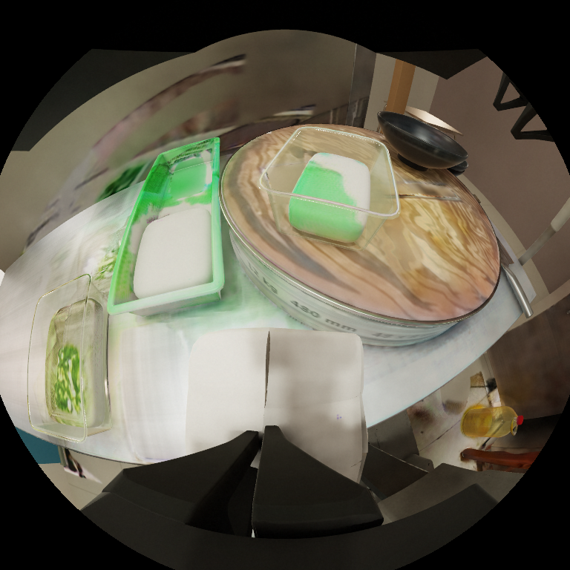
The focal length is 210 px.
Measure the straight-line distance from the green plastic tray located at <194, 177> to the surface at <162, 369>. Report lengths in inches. 15.5
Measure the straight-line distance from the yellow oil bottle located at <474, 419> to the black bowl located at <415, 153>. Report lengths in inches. 52.9
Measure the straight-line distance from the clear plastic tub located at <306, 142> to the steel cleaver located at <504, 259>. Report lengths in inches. 19.1
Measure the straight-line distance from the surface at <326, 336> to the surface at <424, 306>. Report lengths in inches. 5.0
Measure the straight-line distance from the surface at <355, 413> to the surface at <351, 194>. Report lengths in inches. 7.2
